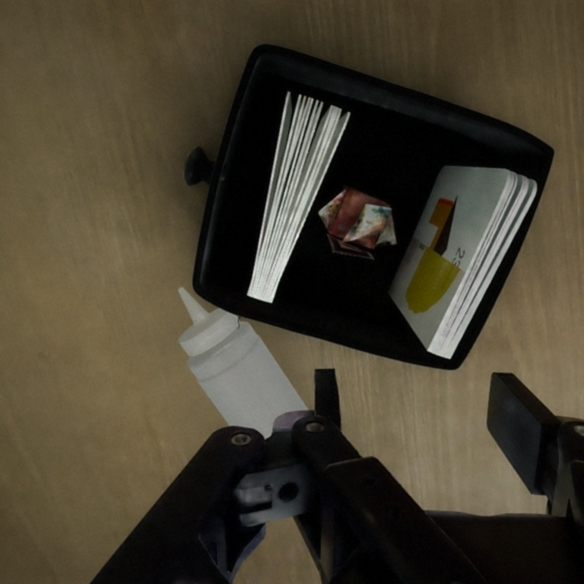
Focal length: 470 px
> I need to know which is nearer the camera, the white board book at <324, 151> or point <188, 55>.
The white board book at <324, 151>
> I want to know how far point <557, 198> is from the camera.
Approximately 30.8 cm
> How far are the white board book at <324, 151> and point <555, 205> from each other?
Approximately 19.7 cm
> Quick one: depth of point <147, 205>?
Approximately 31.2 cm
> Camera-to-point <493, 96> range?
Approximately 29.1 cm
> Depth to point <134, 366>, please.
Approximately 34.5 cm
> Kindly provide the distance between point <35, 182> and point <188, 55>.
Approximately 13.1 cm
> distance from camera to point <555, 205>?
Approximately 31.0 cm
